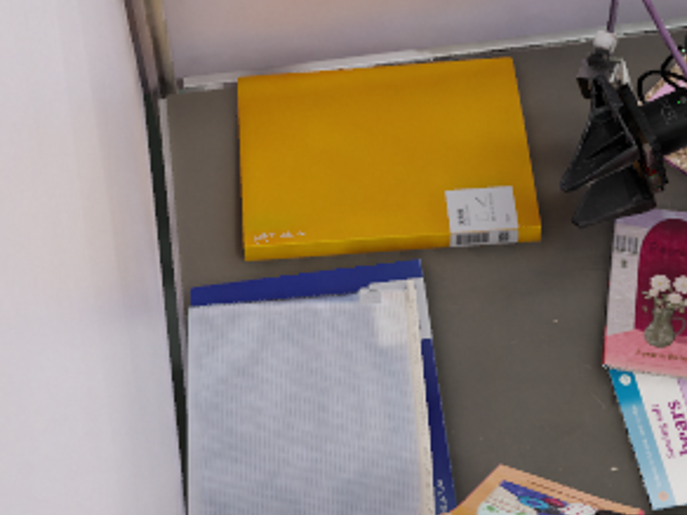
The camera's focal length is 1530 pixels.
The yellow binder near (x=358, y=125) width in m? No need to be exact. 0.3 meters
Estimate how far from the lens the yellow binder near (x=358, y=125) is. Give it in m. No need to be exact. 1.7 meters
